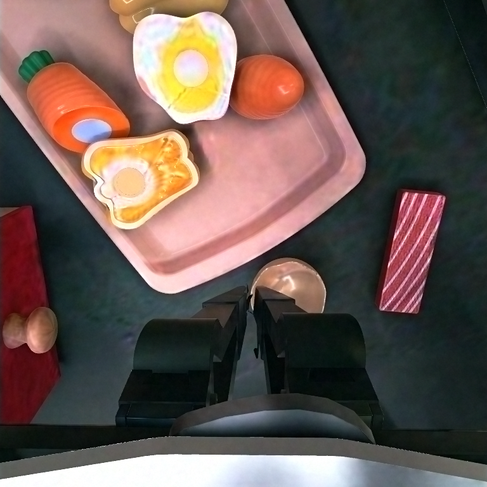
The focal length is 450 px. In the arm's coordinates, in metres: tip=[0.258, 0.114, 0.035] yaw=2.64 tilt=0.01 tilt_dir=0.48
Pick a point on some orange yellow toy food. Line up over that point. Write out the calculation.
Orange yellow toy food: at (130, 176)
Going straight down, the gripper lands at: (250, 245)
Gap right in the image ~ -0.063 m
Gap up in the image ~ 0.043 m
Image right, in the arm's axes = (cos(yaw), sin(yaw)) = (cos(2.64), sin(2.64)) = (-0.877, 0.481)
Image up, in the arm's axes = (-sin(yaw), cos(yaw)) = (-0.481, -0.877)
Move = gap right * image right + gap up * image up = -0.063 * (-0.877, 0.481) + 0.043 * (-0.481, -0.877) = (0.035, -0.068) m
Goal = tip + move = (0.258, 0.114) + (0.035, -0.068) = (0.293, 0.046) m
Distance to move = sqrt(0.035**2 + (-0.068)**2) = 0.076 m
Lined up already (within 0.02 m)? 0.076 >= 0.02, so no
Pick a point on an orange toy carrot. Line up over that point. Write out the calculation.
Orange toy carrot: at (80, 104)
Going straight down, the gripper lands at: (250, 245)
Gap right in the image ~ -0.082 m
Gap up in the image ~ 0.079 m
Image right, in the arm's axes = (cos(yaw), sin(yaw)) = (cos(2.64), sin(2.64)) = (-0.877, 0.481)
Image up, in the arm's axes = (-sin(yaw), cos(yaw)) = (-0.481, -0.877)
Move = gap right * image right + gap up * image up = -0.082 * (-0.877, 0.481) + 0.079 * (-0.481, -0.877) = (0.034, -0.109) m
Goal = tip + move = (0.258, 0.114) + (0.034, -0.109) = (0.292, 0.005) m
Distance to move = sqrt(0.034**2 + (-0.109)**2) = 0.114 m
Lined up already (within 0.02 m)? 0.114 >= 0.02, so no
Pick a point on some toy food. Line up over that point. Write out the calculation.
Toy food: at (182, 81)
Going straight down, the gripper lands at: (250, 245)
Gap right in the image ~ -0.034 m
Gap up in the image ~ 0.090 m
Image right, in the arm's axes = (cos(yaw), sin(yaw)) = (cos(2.64), sin(2.64)) = (-0.877, 0.481)
Image up, in the arm's axes = (-sin(yaw), cos(yaw)) = (-0.481, -0.877)
Move = gap right * image right + gap up * image up = -0.034 * (-0.877, 0.481) + 0.090 * (-0.481, -0.877) = (-0.013, -0.095) m
Goal = tip + move = (0.258, 0.114) + (-0.013, -0.095) = (0.245, 0.019) m
Distance to move = sqrt((-0.013)**2 + (-0.095)**2) = 0.096 m
Lined up already (within 0.02 m)? 0.096 >= 0.02, so no
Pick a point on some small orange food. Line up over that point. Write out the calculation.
Small orange food: at (265, 82)
Going straight down, the gripper lands at: (250, 245)
Gap right in the image ~ 0.007 m
Gap up in the image ~ 0.089 m
Image right, in the arm's axes = (cos(yaw), sin(yaw)) = (cos(2.64), sin(2.64)) = (-0.877, 0.481)
Image up, in the arm's axes = (-sin(yaw), cos(yaw)) = (-0.481, -0.877)
Move = gap right * image right + gap up * image up = 0.007 * (-0.877, 0.481) + 0.089 * (-0.481, -0.877) = (-0.049, -0.075) m
Goal = tip + move = (0.258, 0.114) + (-0.049, -0.075) = (0.209, 0.039) m
Distance to move = sqrt((-0.049)**2 + (-0.075)**2) = 0.090 m
Lined up already (within 0.02 m)? 0.090 >= 0.02, so no
